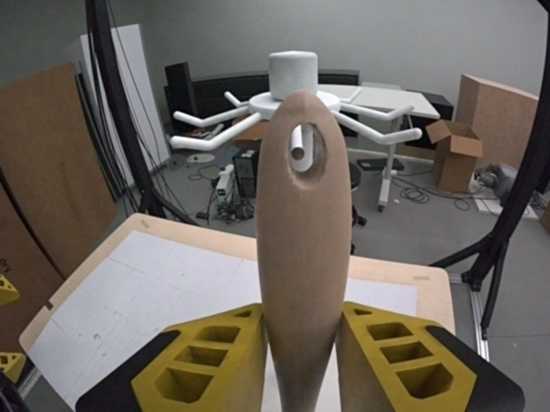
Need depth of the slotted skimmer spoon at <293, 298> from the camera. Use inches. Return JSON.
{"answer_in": 2.5}

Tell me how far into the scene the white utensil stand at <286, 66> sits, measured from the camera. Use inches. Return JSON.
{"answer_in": 3.6}

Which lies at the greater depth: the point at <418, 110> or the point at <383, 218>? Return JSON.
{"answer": "point at <383, 218>"}

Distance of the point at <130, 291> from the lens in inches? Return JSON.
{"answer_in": 20.7}

